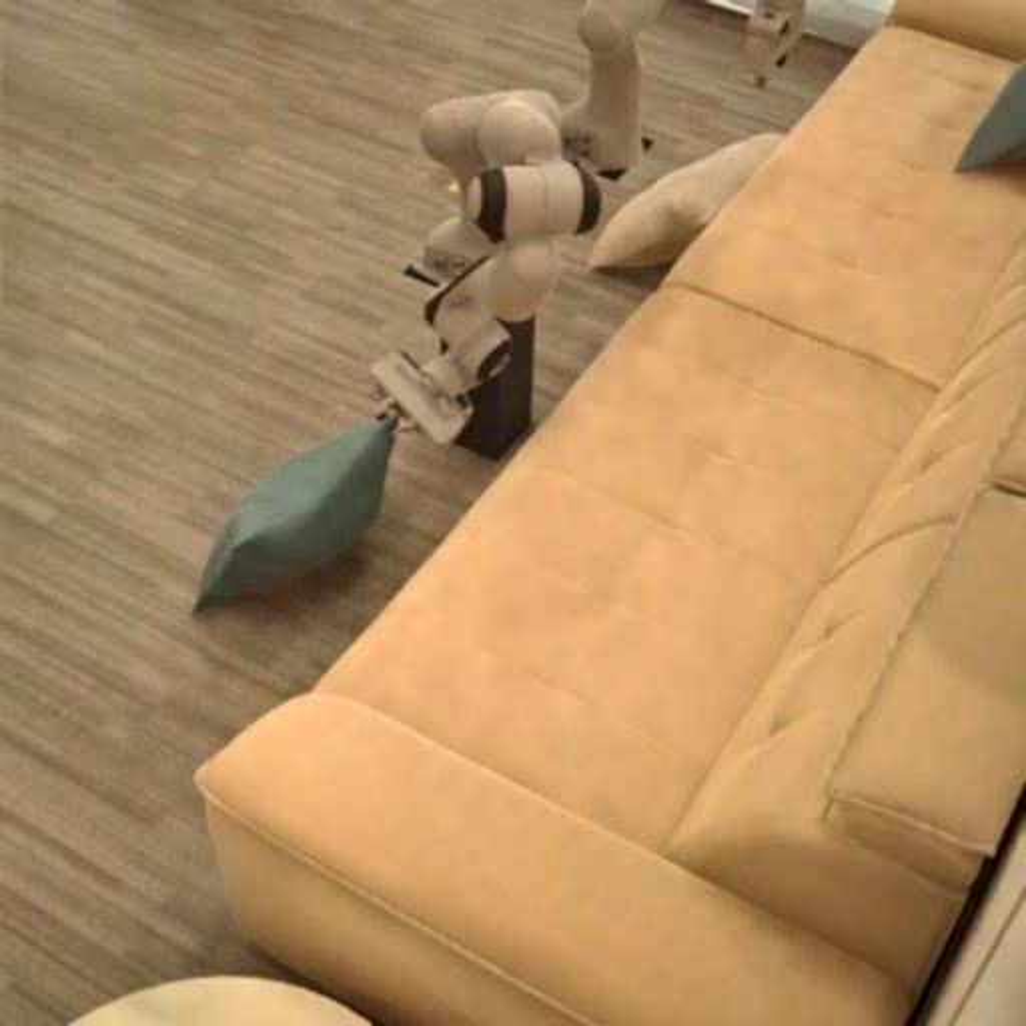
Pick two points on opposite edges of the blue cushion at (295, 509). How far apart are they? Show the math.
Actual size ~ 19.4 cm
Edges: (275, 469), (322, 564)
Size in the image = sqrt((322 - 275)**2 + (564 - 469)**2) = 106 px
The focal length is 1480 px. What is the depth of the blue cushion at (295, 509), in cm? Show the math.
Depth = focal length * actual size / size in the image = 1480 * 19.4 / 106 = 270.9 cm
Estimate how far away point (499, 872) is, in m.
1.89
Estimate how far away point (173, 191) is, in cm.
378.8
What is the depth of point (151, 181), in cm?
381.6
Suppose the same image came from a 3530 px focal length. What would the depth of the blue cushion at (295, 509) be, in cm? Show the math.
Depth = focal length * actual size / size in the image = 3530 * 19.4 / 106 = 646.1 cm
